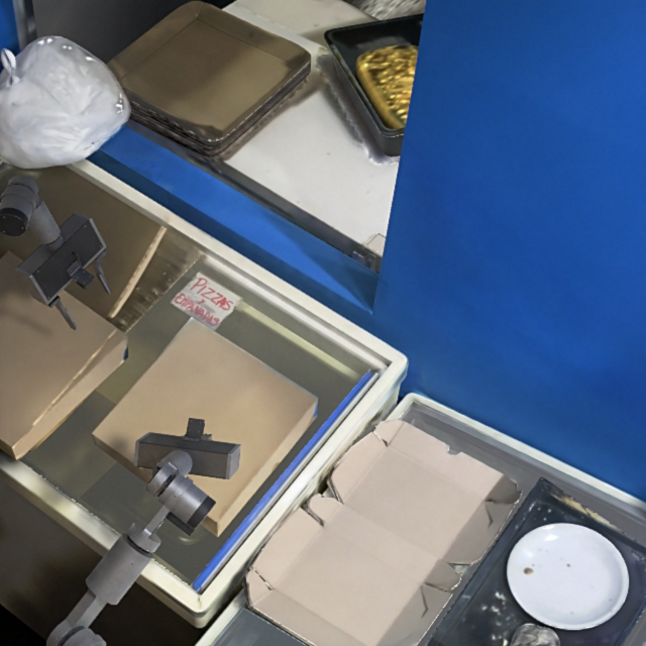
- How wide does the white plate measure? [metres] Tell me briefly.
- Probably around 0.22 metres.
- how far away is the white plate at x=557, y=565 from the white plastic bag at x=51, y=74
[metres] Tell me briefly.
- approx 1.47 metres
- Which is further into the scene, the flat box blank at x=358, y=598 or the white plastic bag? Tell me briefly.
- The white plastic bag is the farther one.
